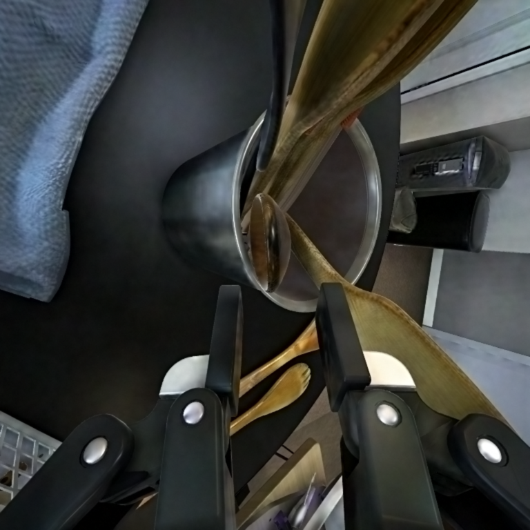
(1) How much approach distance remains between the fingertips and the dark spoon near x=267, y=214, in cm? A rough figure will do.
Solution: 1 cm.
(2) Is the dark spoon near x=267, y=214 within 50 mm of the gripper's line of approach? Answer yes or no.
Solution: Yes.
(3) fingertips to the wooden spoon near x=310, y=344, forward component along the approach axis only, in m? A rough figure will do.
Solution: 0.17 m.
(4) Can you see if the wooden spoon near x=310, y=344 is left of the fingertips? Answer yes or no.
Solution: No.
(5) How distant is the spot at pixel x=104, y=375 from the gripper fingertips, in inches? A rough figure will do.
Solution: 10 in.
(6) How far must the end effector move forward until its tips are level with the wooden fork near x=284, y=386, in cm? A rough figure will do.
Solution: 11 cm.
